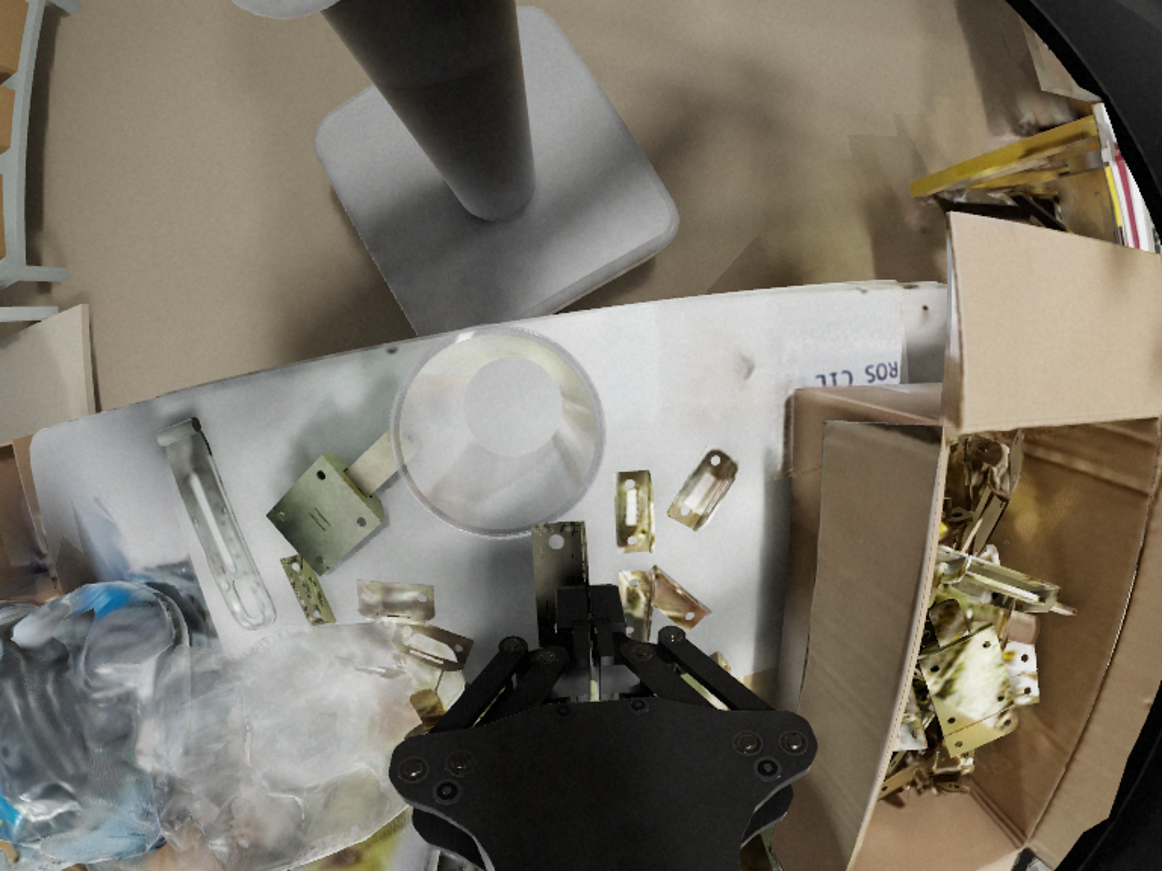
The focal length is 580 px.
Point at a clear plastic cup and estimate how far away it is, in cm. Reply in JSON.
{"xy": [459, 419], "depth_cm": 24.7}
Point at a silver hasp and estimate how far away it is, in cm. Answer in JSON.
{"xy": [224, 569], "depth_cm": 26.1}
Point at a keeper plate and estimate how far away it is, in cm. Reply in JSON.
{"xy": [628, 501], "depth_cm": 26.5}
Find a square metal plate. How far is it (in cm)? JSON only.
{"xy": [324, 523], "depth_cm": 24.5}
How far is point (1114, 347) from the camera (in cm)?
14.3
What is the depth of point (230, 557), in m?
0.260
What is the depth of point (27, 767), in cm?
13.8
